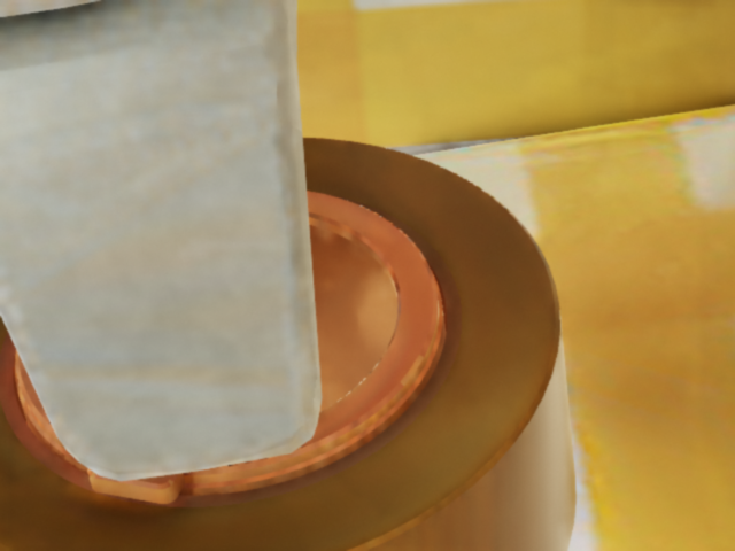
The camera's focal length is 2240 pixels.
Is the point at (691, 241) in excess of 30cm from the lens? yes
Tell me the distance from the viewpoint to the point at (292, 521). about 34.9cm
How far off is the point at (377, 449) from whoever took this picture? about 35.8cm
What's the distance from my viewpoint to the point at (146, 167)? about 29.6cm
The point at (602, 448) or the point at (171, 152), farther from camera? the point at (602, 448)
Please report the distance between the lens and the point at (97, 367). about 31.1cm
How much is the distance from the point at (97, 367) to the point at (171, 152)? about 3.5cm
